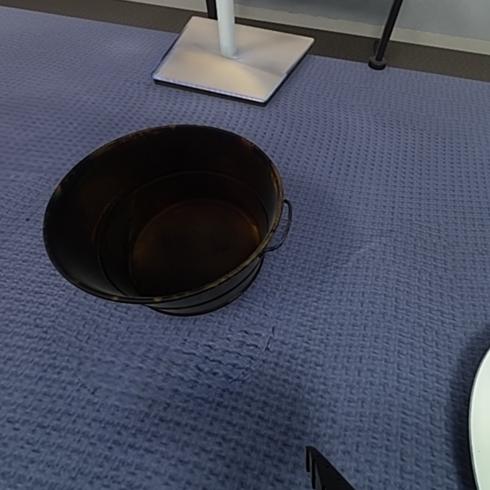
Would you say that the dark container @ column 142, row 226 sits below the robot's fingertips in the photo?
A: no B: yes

A

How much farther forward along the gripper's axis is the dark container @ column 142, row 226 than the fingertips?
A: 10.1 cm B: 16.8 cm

A

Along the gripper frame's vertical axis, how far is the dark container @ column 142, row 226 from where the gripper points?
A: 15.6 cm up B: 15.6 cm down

A

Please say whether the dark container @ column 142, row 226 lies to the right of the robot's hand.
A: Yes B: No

B

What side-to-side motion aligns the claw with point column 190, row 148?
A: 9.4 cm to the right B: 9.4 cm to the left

B

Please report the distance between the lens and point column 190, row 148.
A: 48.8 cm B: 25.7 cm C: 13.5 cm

B

